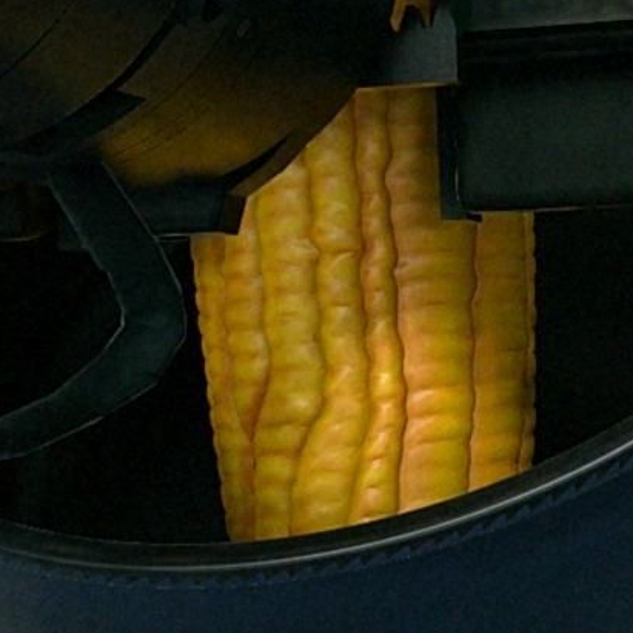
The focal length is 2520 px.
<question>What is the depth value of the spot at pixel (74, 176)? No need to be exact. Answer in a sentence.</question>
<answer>The z-distance from the camera to the spot at pixel (74, 176) is 10 inches.</answer>
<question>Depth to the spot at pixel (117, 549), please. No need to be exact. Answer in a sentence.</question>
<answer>Relative to the camera, the spot at pixel (117, 549) sits at a depth of 11 inches.</answer>
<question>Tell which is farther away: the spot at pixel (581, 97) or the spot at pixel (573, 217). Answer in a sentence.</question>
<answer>Given the spot at pixel (581, 97) and the spot at pixel (573, 217), the farther one from the lens is the spot at pixel (573, 217).</answer>
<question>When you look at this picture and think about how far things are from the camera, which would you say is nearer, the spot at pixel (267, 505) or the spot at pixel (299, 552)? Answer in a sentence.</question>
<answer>The nearer to the camera, of the spot at pixel (267, 505) and the spot at pixel (299, 552), is the spot at pixel (299, 552).</answer>
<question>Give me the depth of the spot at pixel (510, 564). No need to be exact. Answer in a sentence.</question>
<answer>The estimated depth of the spot at pixel (510, 564) from the camera is 11 inches.</answer>
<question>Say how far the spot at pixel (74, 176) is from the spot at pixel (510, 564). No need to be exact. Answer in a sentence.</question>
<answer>The distance from the spot at pixel (74, 176) to the spot at pixel (510, 564) is 3 inches.</answer>
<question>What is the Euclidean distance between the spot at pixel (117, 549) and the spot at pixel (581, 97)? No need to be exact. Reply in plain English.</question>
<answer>Straight-line distance, the spot at pixel (117, 549) to the spot at pixel (581, 97): 3 inches.</answer>
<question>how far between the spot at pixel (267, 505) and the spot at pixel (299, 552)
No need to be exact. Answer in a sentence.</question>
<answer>The real-world distance between the spot at pixel (267, 505) and the spot at pixel (299, 552) is approximately 2 inches.</answer>
